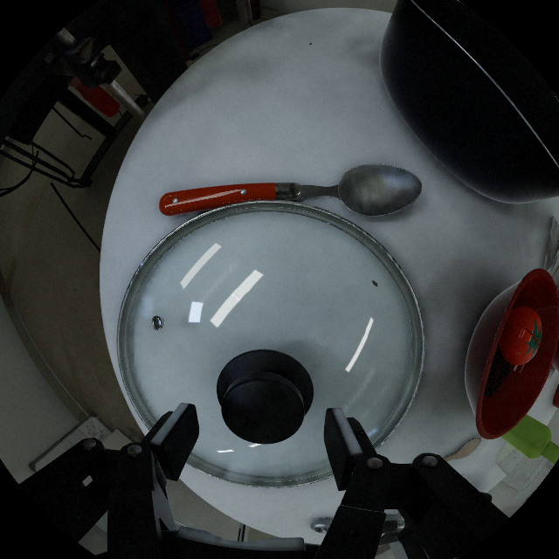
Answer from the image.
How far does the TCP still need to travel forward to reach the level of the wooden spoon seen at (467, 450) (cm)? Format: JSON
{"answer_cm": 5.5}
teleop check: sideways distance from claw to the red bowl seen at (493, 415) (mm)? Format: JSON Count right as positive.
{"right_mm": 229}
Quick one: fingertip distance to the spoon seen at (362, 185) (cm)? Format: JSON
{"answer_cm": 16.6}
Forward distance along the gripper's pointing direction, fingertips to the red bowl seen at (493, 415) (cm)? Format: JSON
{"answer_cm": 2.5}
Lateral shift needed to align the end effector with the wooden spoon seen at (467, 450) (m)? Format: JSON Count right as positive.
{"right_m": 0.251}
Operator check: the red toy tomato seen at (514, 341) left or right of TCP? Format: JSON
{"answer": "right"}
